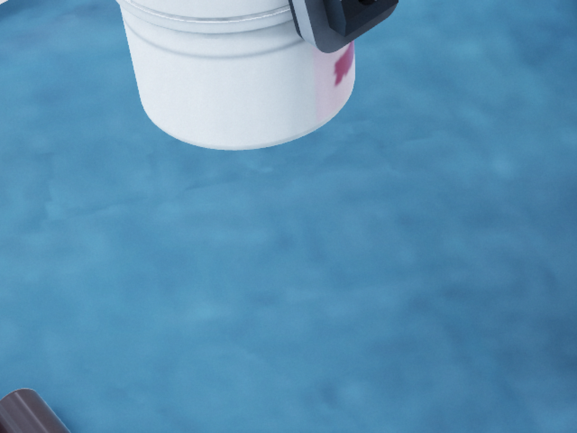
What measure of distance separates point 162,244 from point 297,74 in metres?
0.234

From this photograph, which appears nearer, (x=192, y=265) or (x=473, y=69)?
(x=192, y=265)

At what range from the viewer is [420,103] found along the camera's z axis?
2.305 feet

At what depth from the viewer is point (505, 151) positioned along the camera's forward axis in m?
0.686

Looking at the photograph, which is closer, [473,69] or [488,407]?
[488,407]

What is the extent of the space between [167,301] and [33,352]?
0.045 m

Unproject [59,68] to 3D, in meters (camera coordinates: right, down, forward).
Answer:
(-0.080, -0.052, 0.712)

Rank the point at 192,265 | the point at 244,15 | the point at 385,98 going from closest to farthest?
the point at 244,15 → the point at 192,265 → the point at 385,98

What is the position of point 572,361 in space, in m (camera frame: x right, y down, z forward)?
(0.087, 0.044, 0.620)

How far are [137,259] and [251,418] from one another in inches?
2.93

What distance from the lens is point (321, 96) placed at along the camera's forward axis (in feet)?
1.421

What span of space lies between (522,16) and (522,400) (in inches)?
7.15

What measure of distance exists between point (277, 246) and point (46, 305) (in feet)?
0.251

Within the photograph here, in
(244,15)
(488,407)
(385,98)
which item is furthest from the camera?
(385,98)

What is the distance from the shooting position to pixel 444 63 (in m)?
0.718

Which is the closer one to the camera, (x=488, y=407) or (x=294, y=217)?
(x=488, y=407)

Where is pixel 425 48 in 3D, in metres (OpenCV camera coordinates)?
(0.049, -0.060, 0.723)

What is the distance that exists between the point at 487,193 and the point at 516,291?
45mm

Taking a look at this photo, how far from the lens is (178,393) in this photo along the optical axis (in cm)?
60.8

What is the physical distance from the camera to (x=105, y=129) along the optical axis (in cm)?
69.0

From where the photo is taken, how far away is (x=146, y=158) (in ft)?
2.231

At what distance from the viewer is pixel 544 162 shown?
68.2 centimetres

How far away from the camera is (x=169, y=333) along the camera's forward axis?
625mm
